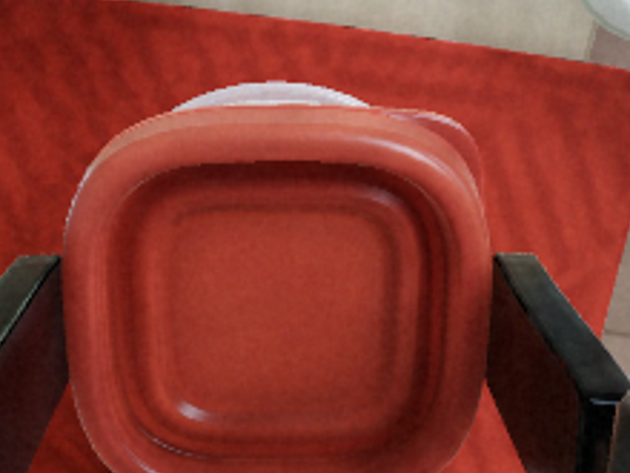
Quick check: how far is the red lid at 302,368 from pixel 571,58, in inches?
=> 4.8 in
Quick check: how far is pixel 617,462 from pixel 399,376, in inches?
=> 2.2 in
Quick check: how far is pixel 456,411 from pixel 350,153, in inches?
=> 1.8 in
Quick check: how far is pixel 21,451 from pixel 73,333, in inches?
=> 0.8 in
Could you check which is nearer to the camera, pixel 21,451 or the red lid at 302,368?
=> Pixel 21,451
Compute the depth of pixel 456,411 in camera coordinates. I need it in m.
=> 0.124 m
